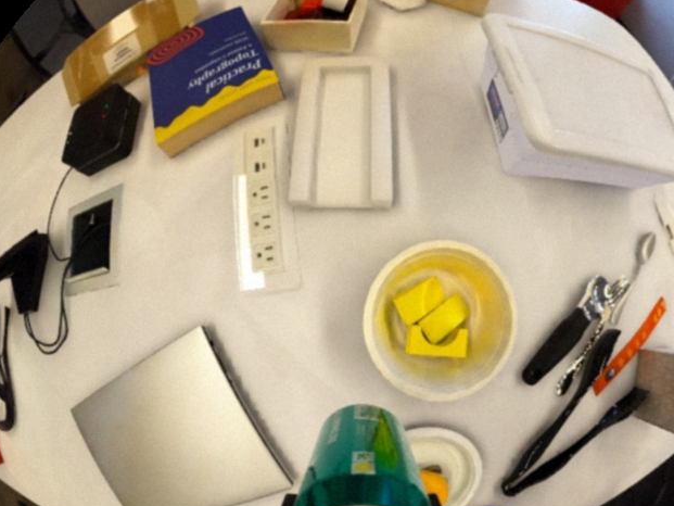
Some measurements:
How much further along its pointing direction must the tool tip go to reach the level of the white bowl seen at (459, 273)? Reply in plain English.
For the fingertips to be even with the white bowl seen at (459, 273), the arm must advance 180 millimetres.
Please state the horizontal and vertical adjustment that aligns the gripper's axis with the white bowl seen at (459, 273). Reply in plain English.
Before approaching the white bowl seen at (459, 273), the arm must first move 106 millimetres right and 138 millimetres up.
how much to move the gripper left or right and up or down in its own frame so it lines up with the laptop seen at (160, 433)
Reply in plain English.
To center the laptop seen at (160, 433) on the tool axis, the gripper moves 267 millimetres left and 70 millimetres down.
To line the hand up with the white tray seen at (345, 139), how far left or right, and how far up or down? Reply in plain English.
The in-plane displacement between the gripper axis and the white tray seen at (345, 139) amounts to 19 millimetres left and 302 millimetres up.
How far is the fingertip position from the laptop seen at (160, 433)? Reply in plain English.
The distance separating the laptop from the fingertips is 331 millimetres.
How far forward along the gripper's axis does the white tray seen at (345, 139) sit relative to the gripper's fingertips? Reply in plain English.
Measured along the approach axis, the fingertips are short of the white tray seen at (345, 139) by 191 millimetres.
